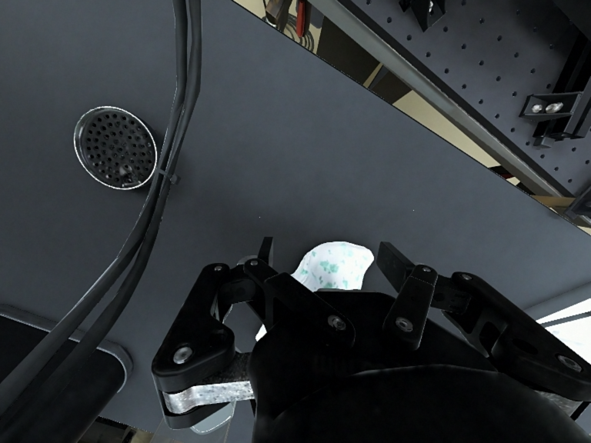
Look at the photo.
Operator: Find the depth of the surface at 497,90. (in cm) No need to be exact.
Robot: approximately 24cm
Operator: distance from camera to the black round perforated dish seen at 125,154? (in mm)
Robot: approximately 222mm
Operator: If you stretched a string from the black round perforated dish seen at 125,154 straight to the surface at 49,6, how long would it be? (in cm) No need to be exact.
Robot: approximately 18cm
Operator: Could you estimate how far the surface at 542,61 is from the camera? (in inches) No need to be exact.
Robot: approximately 9in
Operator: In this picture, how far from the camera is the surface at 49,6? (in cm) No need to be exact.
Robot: approximately 21cm
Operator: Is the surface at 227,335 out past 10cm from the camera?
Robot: no
